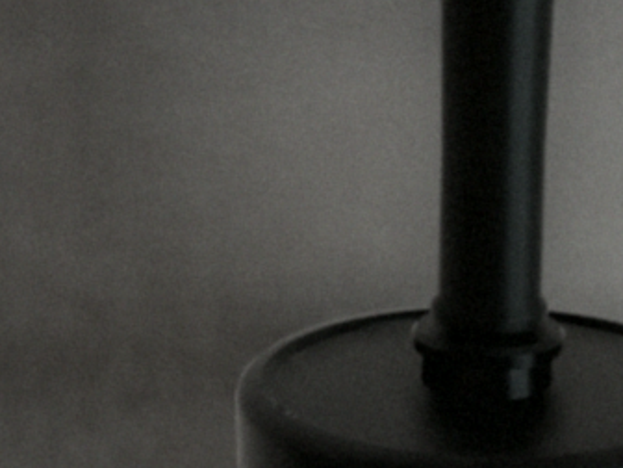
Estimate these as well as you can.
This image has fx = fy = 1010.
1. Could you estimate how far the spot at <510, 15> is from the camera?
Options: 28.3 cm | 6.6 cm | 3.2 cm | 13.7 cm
6.6 cm
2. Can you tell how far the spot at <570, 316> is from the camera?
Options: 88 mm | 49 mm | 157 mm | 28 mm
88 mm
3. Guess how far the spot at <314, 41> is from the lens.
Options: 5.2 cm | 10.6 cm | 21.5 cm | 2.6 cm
10.6 cm
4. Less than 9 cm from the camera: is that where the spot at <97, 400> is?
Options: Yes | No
No
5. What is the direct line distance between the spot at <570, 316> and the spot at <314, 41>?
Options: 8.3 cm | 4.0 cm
4.0 cm
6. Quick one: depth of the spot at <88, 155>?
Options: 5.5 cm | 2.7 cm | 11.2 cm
11.2 cm
